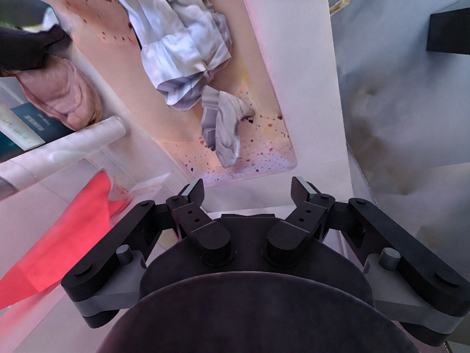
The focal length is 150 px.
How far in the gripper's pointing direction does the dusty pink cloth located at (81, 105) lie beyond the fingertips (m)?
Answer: 0.177 meters
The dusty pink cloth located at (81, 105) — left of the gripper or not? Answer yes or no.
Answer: Yes
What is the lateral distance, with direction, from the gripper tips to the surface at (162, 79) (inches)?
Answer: Left: 6.1 inches
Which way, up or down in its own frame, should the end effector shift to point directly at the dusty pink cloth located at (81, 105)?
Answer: Up
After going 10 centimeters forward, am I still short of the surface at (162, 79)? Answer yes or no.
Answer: Yes
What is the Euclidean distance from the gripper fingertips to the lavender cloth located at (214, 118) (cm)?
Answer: 23.9 centimeters
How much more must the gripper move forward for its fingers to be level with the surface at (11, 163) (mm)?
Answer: 59 millimeters
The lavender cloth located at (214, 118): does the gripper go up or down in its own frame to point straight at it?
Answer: Up
